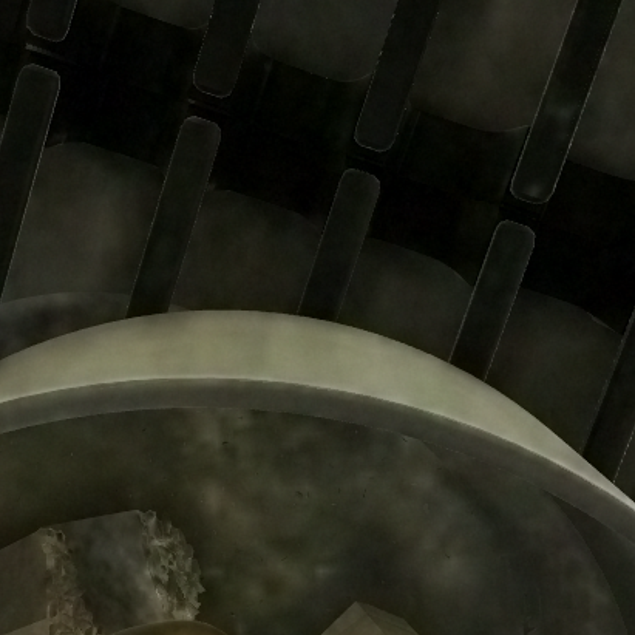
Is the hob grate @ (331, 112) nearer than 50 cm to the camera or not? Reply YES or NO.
YES.
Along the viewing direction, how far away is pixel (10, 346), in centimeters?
32.1 cm.
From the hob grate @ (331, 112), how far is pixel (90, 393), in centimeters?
14.7 cm.
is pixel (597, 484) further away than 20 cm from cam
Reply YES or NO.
NO.
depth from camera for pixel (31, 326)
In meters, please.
0.323 m.
